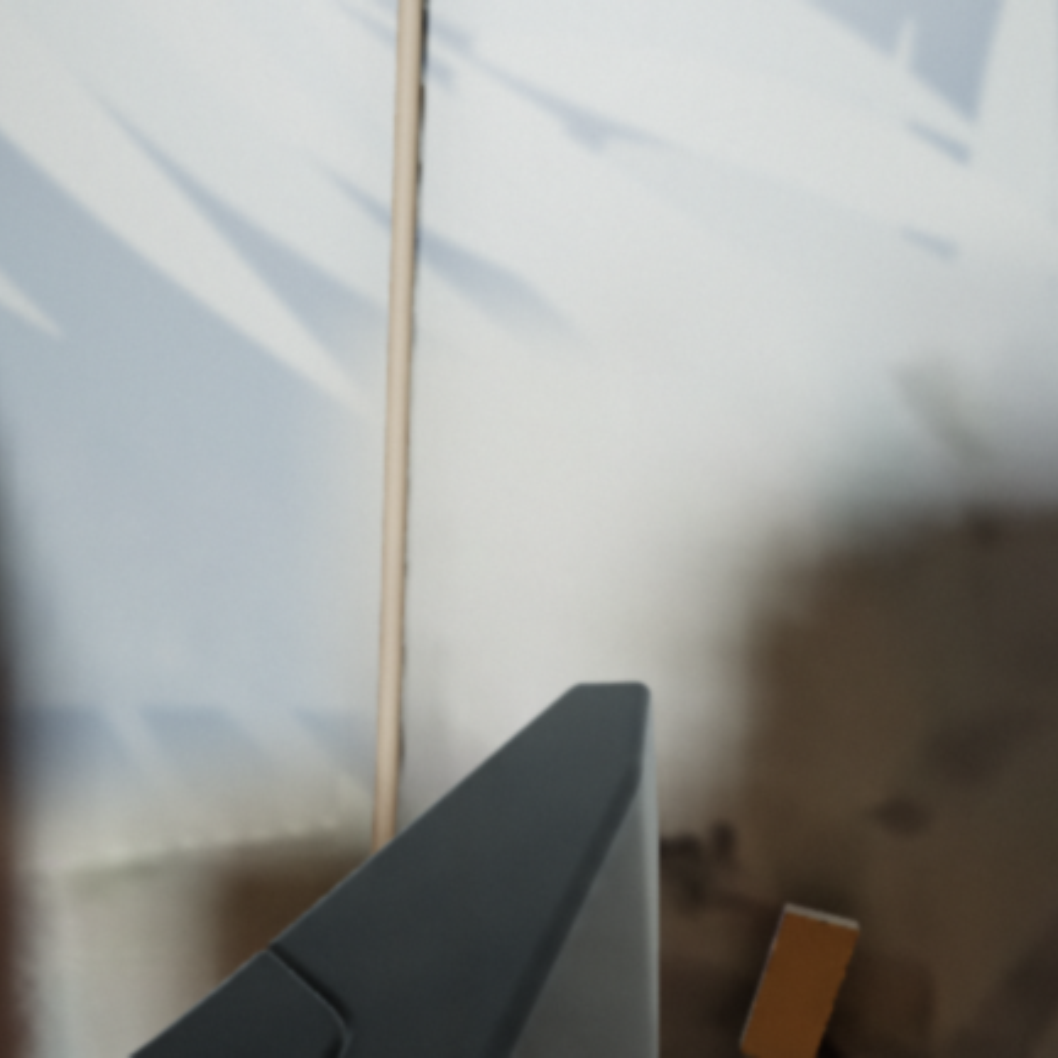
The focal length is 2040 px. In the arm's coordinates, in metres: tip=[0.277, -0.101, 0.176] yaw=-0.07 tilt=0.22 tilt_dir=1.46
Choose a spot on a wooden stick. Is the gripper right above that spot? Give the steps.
Wooden stick: pixel (395, 446)
Where the gripper would land: (767, 414)
Error right in the picture ≈ -0.046 m
Error up in the picture ≈ -0.002 m
Picture right, in the arm's axes = (cos(yaw), sin(yaw)) = (cos(-0.07), sin(-0.07)) = (0.998, -0.070)
Picture up, in the arm's axes = (-sin(yaw), cos(yaw)) = (0.070, 0.998)
Move = error right × picture right + error up × picture up = -0.046 × (0.998, -0.070) + (-0.002) × (0.070, 0.998) = (-0.046, 0.001) m
Target = tip + move = (0.277, -0.101) + (-0.046, 0.001) = (0.231, -0.100) m
Distance to move = √((-0.046)² + 0.001²) = 0.046 m
Lined up (within 0.02 m)? 0.046 ≥ 0.02, so no
